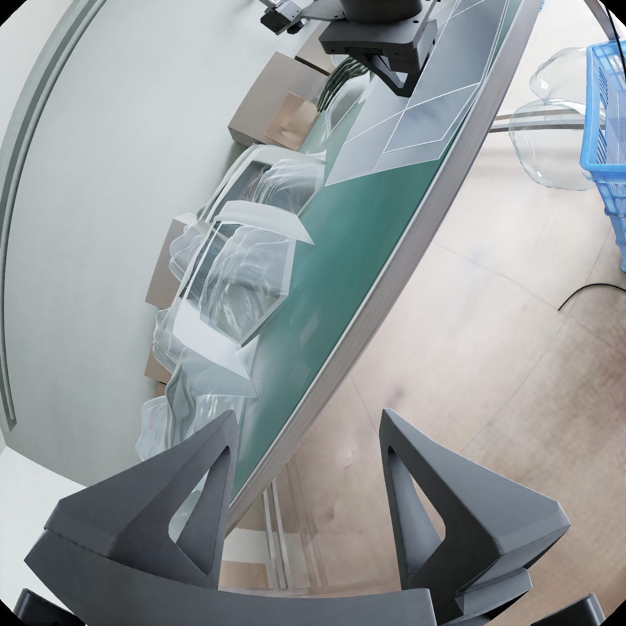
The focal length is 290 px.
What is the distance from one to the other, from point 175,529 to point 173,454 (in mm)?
744

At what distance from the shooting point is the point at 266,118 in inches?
51.84

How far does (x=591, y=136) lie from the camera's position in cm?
29.7

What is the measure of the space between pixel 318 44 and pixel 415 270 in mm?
1398

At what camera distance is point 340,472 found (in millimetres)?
1248

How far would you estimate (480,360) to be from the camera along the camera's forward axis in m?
0.846

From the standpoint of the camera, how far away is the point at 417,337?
117.4 centimetres

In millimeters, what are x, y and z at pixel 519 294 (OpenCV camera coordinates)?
(670, -61, 784)

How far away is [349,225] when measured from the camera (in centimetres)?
25.5

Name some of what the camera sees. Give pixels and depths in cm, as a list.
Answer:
- blue plastic crate [601,180]: 30.1 cm
- carton [286,122]: 107.7 cm

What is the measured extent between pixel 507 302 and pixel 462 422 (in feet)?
1.382

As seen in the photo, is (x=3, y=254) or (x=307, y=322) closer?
(x=307, y=322)

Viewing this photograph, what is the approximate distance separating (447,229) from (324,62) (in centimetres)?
115.6

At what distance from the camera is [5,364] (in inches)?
30.63

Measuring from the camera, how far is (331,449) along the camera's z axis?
1394mm

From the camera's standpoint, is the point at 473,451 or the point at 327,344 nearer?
the point at 327,344

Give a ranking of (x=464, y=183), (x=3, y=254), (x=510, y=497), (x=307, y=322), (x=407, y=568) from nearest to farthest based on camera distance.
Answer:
(x=510, y=497) → (x=407, y=568) → (x=307, y=322) → (x=3, y=254) → (x=464, y=183)

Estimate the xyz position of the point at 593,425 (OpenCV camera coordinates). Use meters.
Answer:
(0.674, 0.270, 0.431)
